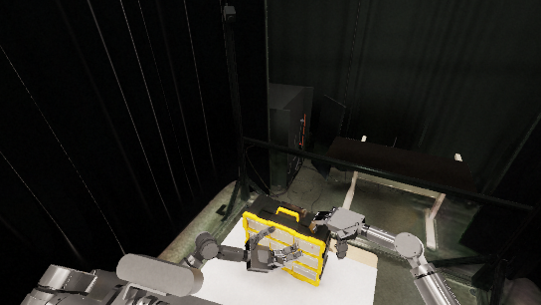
Between the spot at (229, 17) and the spot at (256, 152), the greater distance from the camera belongs to the spot at (256, 152).
The spot at (272, 109) has a depth from the camera of 2.3 m.
The camera sees the spot at (270, 281) at a depth of 1.1 m.
The distance between the lens and the spot at (331, 269) is 1.2 m.
The 3D distance between the spot at (189, 180) and the spot at (527, 227) comes to 2.5 m.
